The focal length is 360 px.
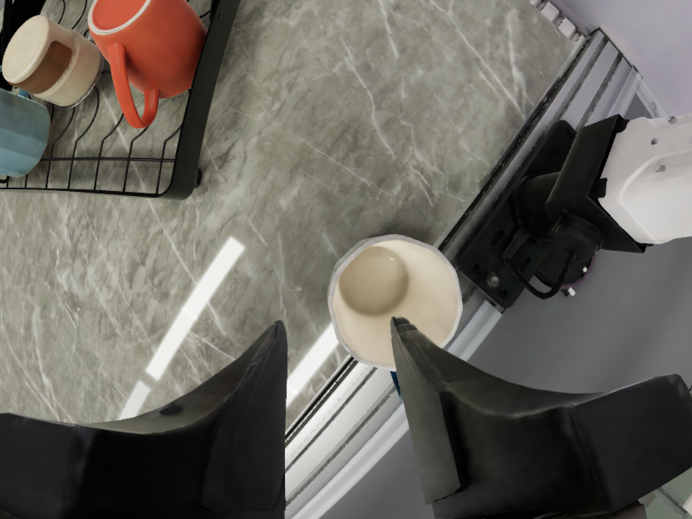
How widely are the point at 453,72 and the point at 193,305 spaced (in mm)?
338

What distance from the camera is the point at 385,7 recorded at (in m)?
0.30

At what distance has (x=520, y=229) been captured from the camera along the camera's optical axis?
296mm

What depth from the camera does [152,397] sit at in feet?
1.04

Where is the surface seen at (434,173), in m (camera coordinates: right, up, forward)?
(0.082, 0.080, 0.317)

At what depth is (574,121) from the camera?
0.32 metres

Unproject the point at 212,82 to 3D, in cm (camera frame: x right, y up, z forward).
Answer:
(-11.6, 15.3, 26.7)

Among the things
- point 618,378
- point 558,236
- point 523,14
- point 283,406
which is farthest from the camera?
point 618,378

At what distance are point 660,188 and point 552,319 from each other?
250mm

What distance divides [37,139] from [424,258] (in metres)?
0.38

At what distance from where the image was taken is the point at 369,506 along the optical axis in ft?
1.12

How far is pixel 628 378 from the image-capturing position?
359mm

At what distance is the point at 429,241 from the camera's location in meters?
0.32

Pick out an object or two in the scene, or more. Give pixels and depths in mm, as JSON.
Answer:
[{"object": "cream cup", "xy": [79, 68], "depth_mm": 229}, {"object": "light blue cup", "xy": [2, 121], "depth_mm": 192}, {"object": "orange cup", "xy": [170, 47], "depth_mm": 207}, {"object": "black dish rack", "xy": [216, 49], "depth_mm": 253}]

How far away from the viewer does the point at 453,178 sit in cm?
31.9

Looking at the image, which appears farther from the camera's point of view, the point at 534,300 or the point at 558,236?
the point at 534,300

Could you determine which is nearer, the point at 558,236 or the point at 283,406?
the point at 283,406

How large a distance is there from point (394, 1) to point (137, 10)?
250mm
